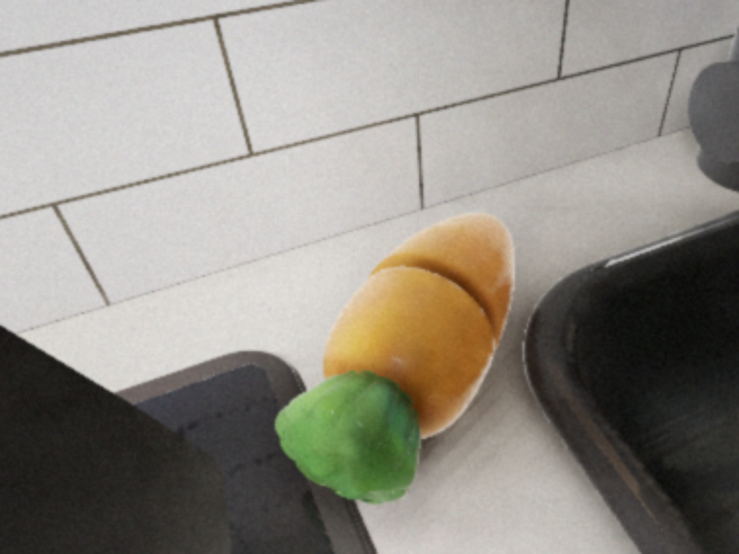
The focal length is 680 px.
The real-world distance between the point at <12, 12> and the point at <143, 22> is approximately 2.4 cm.
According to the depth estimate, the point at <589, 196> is 22.6 cm from the camera.
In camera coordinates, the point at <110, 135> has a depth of 18.0 cm.
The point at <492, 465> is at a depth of 15.7 cm.
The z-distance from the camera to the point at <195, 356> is 19.2 cm.
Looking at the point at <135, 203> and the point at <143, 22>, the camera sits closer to the point at <143, 22>.
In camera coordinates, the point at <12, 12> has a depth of 15.7 cm.
